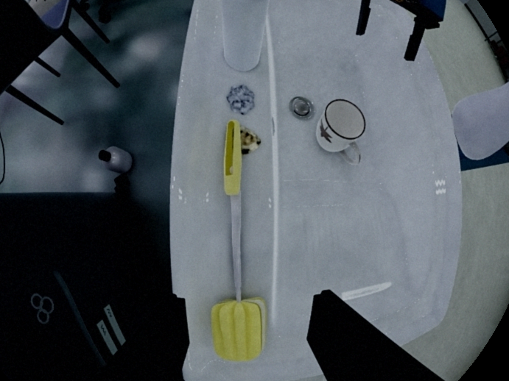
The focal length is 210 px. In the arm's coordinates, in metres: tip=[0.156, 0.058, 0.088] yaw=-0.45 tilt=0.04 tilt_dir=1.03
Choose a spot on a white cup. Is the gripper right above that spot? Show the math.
White cup: at (330, 127)
Going straight down, the gripper lands at: (239, 242)
Offset right in the picture ≈ 0.149 m
Offset up in the picture ≈ 0.156 m
Picture right, in the arm's axes = (cos(yaw), sin(yaw)) = (cos(-0.45), sin(-0.45)) = (0.900, -0.435)
Picture up, in the arm's axes = (-sin(yaw), cos(yaw)) = (0.435, 0.900)
Move = offset right × picture right + offset up × picture up = 0.149 × (0.900, -0.435) + 0.156 × (0.435, 0.900) = (0.202, 0.076) m
Goal = tip + move = (0.156, 0.058) + (0.202, 0.076) = (0.358, 0.134) m
Distance to move = √(0.202² + 0.076²) = 0.216 m
Lined up (within 0.02 m)? 0.216 ≥ 0.02, so no
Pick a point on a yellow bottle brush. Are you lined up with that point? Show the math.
Yellow bottle brush: at (241, 331)
Going straight down, the gripper lands at: (239, 242)
Offset right in the picture ≈ 0.001 m
Offset up in the picture ≈ -0.090 m
Picture right, in the arm's axes = (cos(yaw), sin(yaw)) = (cos(-0.45), sin(-0.45)) = (0.900, -0.435)
Picture up, in the arm's axes = (-sin(yaw), cos(yaw)) = (0.435, 0.900)
Move = offset right × picture right + offset up × picture up = 0.001 × (0.900, -0.435) + (-0.090) × (0.435, 0.900) = (-0.038, -0.081) m
Goal = tip + move = (0.156, 0.058) + (-0.038, -0.081) = (0.118, -0.023) m
Distance to move = √((-0.038)² + (-0.081)²) = 0.089 m
Lined up (within 0.02 m)? 0.089 ≥ 0.02, so no
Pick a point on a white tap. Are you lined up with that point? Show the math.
White tap: at (241, 47)
Going straight down, the gripper lands at: (239, 242)
Offset right in the picture ≈ 0.004 m
Offset up in the picture ≈ 0.212 m
Picture right, in the arm's axes = (cos(yaw), sin(yaw)) = (cos(-0.45), sin(-0.45)) = (0.900, -0.435)
Picture up, in the arm's axes = (-sin(yaw), cos(yaw)) = (0.435, 0.900)
Move = offset right × picture right + offset up × picture up = 0.004 × (0.900, -0.435) + 0.212 × (0.435, 0.900) = (0.096, 0.189) m
Goal = tip + move = (0.156, 0.058) + (0.096, 0.189) = (0.252, 0.247) m
Distance to move = √(0.096² + 0.189²) = 0.212 m
Lined up (within 0.02 m)? 0.212 ≥ 0.02, so no
